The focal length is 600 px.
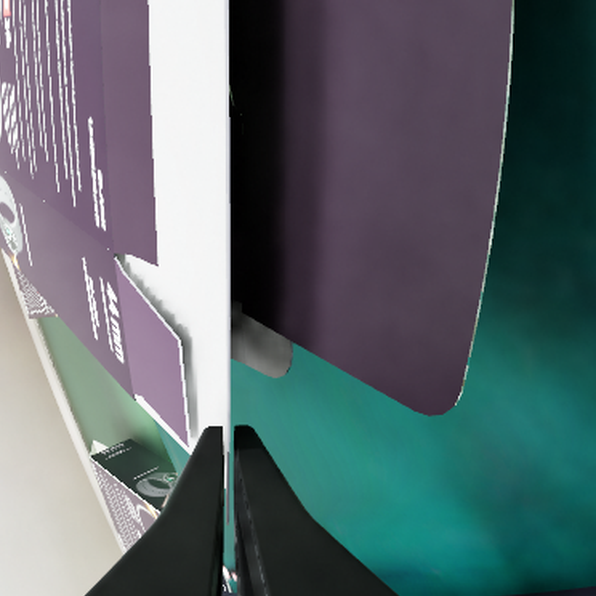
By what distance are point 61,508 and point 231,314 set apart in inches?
28.10

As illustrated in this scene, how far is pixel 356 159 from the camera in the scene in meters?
0.073

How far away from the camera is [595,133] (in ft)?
0.288

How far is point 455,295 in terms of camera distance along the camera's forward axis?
0.068 m

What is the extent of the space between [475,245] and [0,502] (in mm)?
771

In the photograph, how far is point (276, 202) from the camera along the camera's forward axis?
86 mm

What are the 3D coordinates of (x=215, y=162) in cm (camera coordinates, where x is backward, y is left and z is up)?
(-8.9, 1.2, 2.0)

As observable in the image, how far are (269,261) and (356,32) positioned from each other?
0.123 ft

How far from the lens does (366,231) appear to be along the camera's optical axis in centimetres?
7.5

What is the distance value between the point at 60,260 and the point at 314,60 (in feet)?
0.359

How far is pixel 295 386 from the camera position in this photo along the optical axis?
17.9 centimetres

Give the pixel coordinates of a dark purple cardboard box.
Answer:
(154, 13)

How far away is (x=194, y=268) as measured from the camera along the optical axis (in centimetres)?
10.2

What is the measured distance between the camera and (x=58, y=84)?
4.91 inches

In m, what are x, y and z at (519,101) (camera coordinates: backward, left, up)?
(-0.096, -0.039, 0.033)
